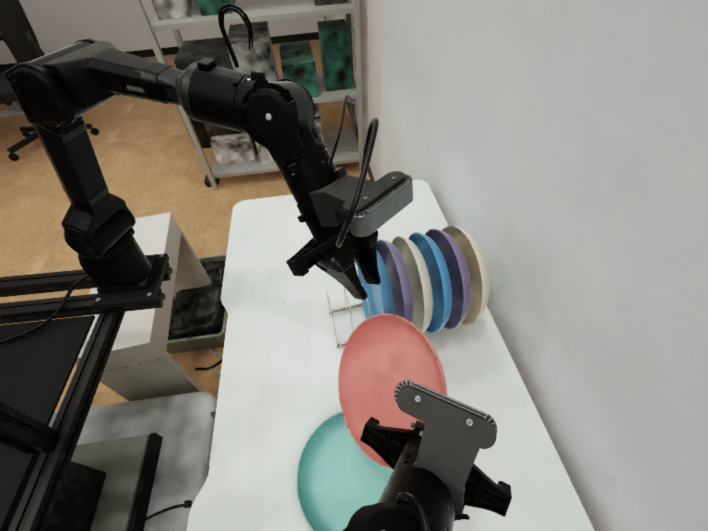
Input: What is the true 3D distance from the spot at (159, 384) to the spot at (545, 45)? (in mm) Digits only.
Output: 1363
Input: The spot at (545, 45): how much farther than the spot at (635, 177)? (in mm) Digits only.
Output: 114
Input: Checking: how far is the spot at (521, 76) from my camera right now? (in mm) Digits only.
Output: 576
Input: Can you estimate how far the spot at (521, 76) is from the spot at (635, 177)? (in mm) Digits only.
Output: 281
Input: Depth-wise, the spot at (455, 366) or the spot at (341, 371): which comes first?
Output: spot at (341, 371)
